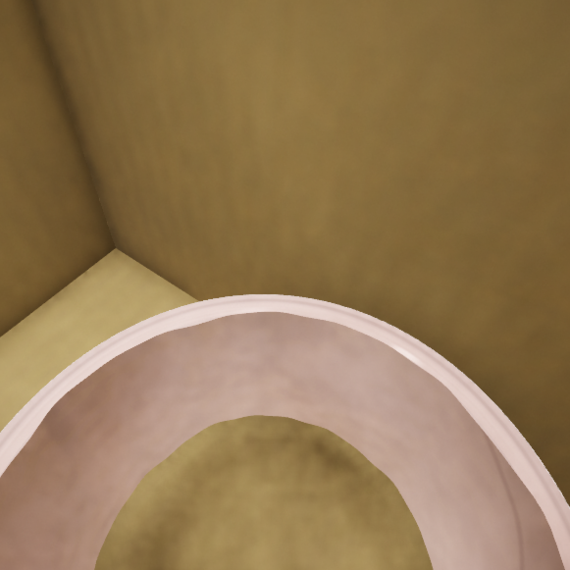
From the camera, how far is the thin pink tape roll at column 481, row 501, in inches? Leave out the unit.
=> 2.7
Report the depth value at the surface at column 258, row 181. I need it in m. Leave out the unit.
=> 0.098
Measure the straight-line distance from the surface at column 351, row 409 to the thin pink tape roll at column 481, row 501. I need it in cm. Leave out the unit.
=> 3.2
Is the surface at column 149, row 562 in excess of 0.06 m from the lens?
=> Yes
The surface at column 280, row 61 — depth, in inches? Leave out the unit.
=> 2.9
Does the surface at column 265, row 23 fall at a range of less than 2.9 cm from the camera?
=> No
